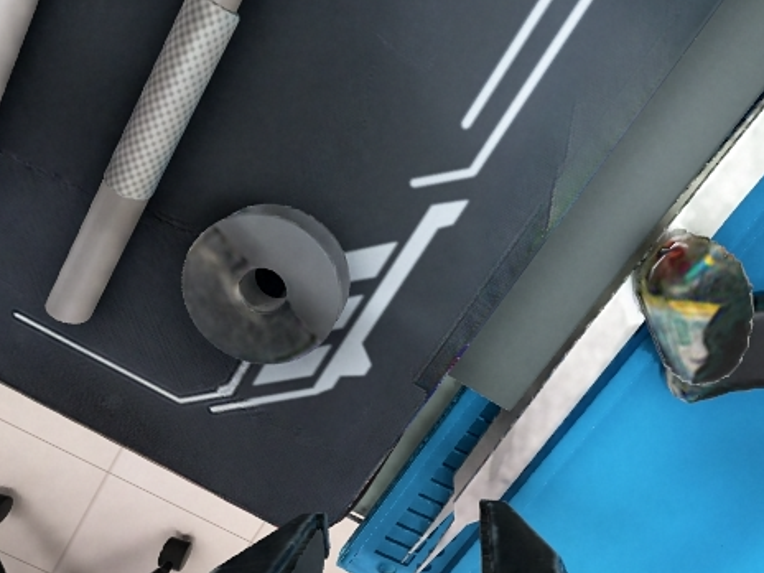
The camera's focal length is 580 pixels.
teleop here, will the grey spool fit between the pads at 0.8 inches open?
[1] No
[2] Yes
1
How far does the camera sit from the grey spool?
[1] 4.2 inches
[2] 2.1 inches
[3] 5.9 inches
[4] 2.9 inches
1
how far away is the silver craft knife at (196, 65) from the grey spool at (216, 265)
[1] 0.2 inches
[2] 0.7 inches
[3] 1.4 inches
[4] 0.3 inches
3
